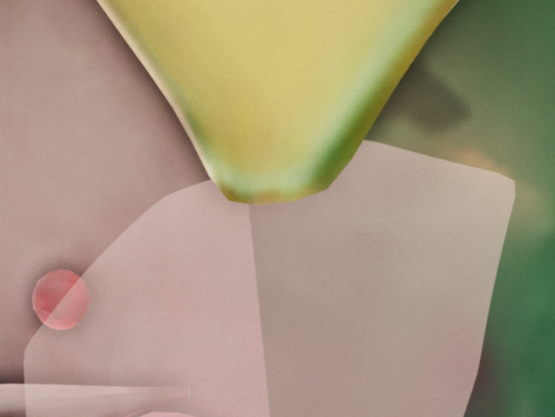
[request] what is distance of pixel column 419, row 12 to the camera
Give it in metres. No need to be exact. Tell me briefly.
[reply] 0.07 m, roughly.
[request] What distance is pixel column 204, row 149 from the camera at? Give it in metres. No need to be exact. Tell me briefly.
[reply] I'd say 0.08 m.
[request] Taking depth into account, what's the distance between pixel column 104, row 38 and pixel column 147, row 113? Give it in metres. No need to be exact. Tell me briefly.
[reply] Just about 0.01 m.
